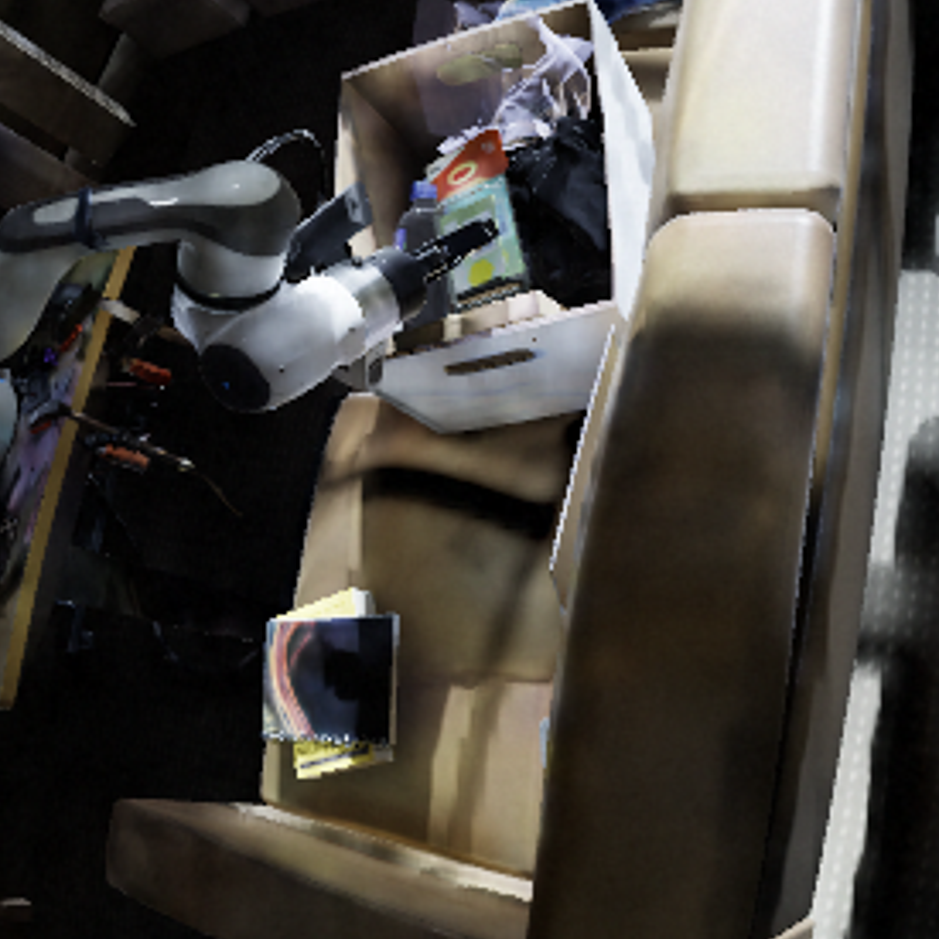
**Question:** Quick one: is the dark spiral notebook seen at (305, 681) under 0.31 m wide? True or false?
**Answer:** true

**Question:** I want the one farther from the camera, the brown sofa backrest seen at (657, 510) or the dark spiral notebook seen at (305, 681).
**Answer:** the dark spiral notebook

